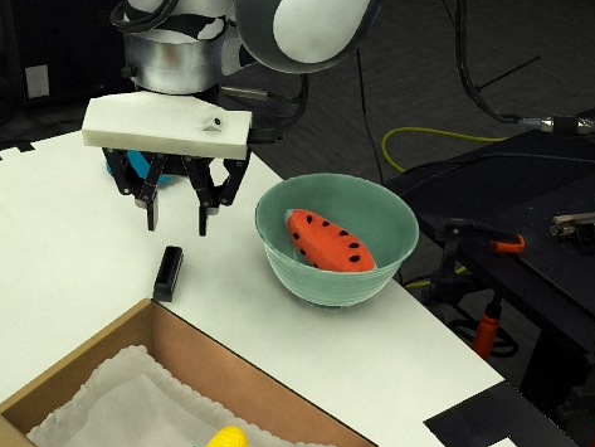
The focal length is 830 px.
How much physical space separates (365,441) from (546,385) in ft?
1.923

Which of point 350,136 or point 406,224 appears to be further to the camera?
point 350,136

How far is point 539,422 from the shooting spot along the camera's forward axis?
0.769 meters

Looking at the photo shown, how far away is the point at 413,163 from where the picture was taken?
253.2cm

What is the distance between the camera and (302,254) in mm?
883

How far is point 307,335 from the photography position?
0.831 meters

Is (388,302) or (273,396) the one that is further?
(388,302)

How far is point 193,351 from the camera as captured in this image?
685 mm

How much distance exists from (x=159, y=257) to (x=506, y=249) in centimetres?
42.5

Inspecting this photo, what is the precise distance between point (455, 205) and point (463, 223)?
0.107 meters

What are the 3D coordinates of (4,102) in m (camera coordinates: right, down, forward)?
(-0.920, -0.379, 2.585)

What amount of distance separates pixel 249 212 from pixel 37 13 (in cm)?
170.0

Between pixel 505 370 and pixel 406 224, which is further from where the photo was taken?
pixel 505 370

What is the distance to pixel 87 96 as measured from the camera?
2635mm

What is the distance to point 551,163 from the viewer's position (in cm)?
122.5

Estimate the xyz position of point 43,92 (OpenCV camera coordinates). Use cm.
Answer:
(-78.5, -40.4, 254.6)

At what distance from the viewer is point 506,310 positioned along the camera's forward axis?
2.040 m
